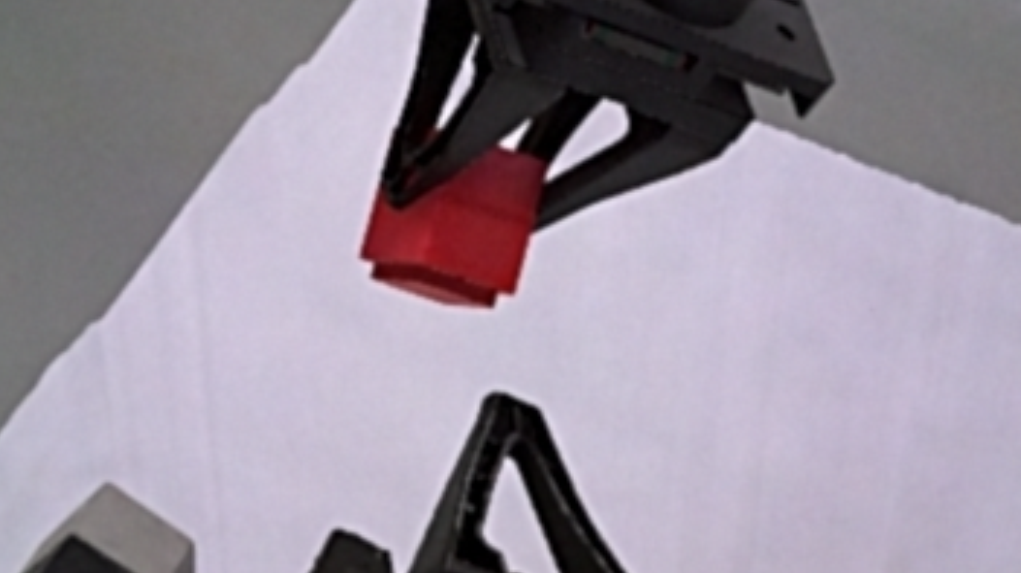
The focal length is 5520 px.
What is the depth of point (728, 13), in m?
1.393
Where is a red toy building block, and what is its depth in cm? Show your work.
Position in the image: (426, 254)
Edge pixels: (375, 199), (528, 240)
Span in the image = √((528 - 375)² + (240 - 199)²) = 158 px
Actual span ≈ 4.2 cm
Distance from the camera = focal length · actual span / span in the image = 5520 · 4.2 / 158 = 146.7 cm
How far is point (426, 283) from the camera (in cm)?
143.4
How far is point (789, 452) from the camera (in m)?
1.590
